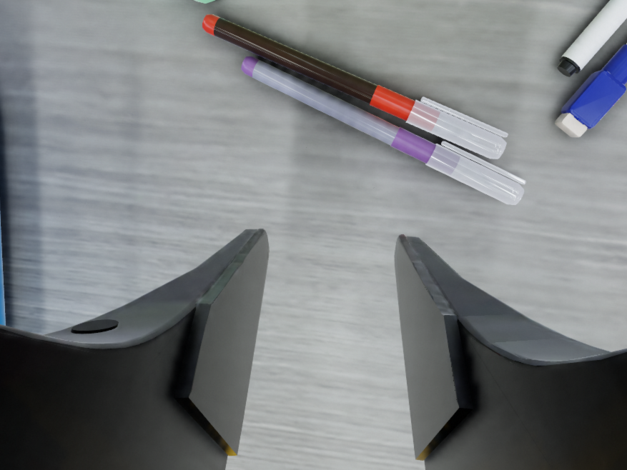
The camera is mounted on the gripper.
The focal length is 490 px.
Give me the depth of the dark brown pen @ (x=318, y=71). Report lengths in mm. The dark brown pen @ (x=318, y=71) sits about 216 mm away.
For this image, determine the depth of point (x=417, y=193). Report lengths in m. The depth is 0.230 m.
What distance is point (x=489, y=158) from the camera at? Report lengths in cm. That's 22.2 cm.
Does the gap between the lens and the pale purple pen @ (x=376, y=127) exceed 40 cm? no
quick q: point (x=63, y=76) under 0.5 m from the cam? yes
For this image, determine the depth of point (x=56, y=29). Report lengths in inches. It's roughly 9.4 in from the lens.
